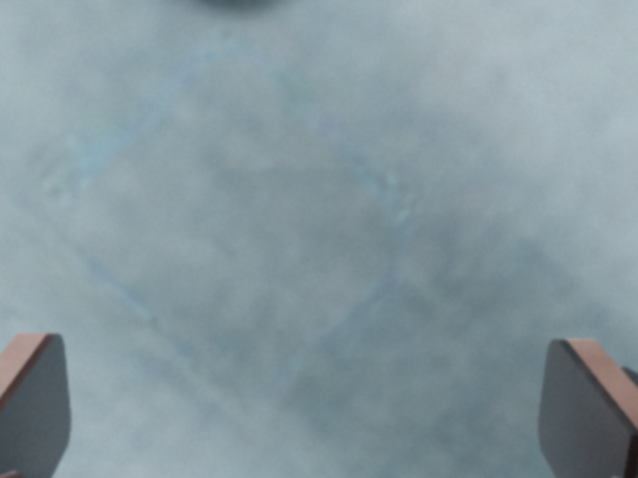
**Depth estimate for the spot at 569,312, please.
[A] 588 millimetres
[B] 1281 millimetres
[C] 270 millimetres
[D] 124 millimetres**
[C] 270 millimetres

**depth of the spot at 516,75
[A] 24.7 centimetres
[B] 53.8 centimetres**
[A] 24.7 centimetres

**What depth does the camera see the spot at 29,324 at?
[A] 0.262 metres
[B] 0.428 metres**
[A] 0.262 metres

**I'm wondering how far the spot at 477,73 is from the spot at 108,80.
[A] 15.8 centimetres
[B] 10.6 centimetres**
[B] 10.6 centimetres

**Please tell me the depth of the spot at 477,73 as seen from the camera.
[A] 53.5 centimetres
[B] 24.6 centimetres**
[B] 24.6 centimetres

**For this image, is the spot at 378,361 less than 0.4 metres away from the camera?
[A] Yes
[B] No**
[A] Yes

